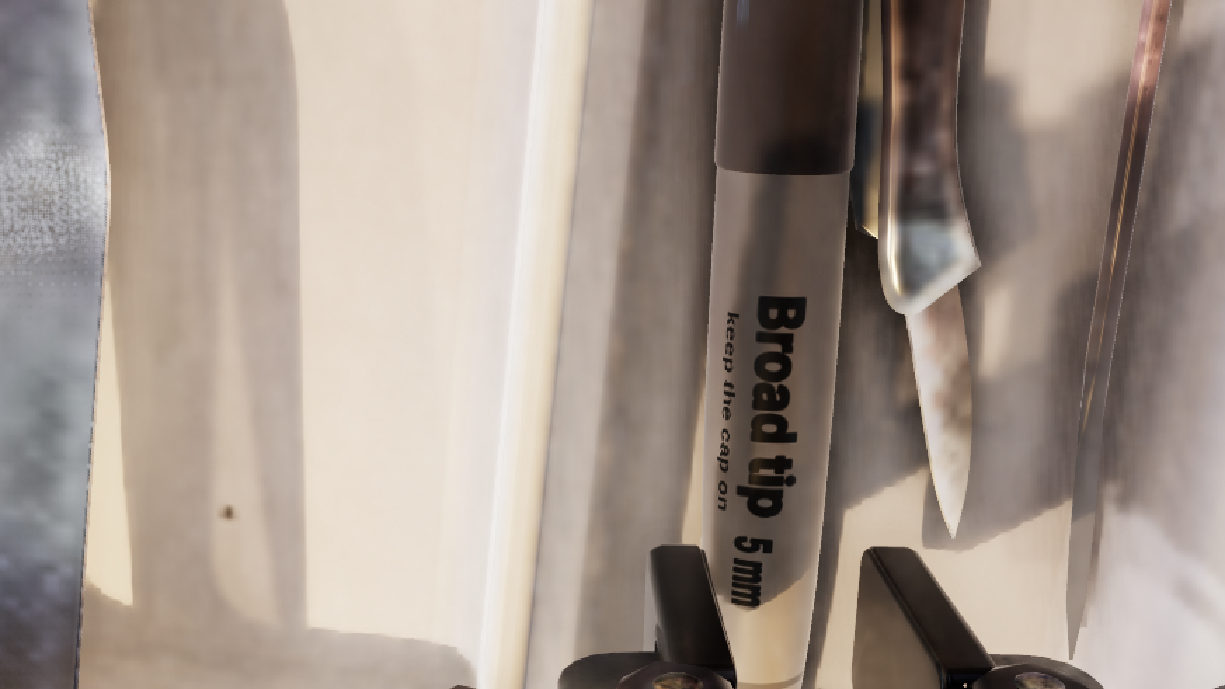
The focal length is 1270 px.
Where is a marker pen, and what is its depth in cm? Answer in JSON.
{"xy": [750, 347], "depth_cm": 17.3}
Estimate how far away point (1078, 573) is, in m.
0.188
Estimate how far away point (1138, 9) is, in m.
0.174
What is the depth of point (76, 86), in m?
0.153
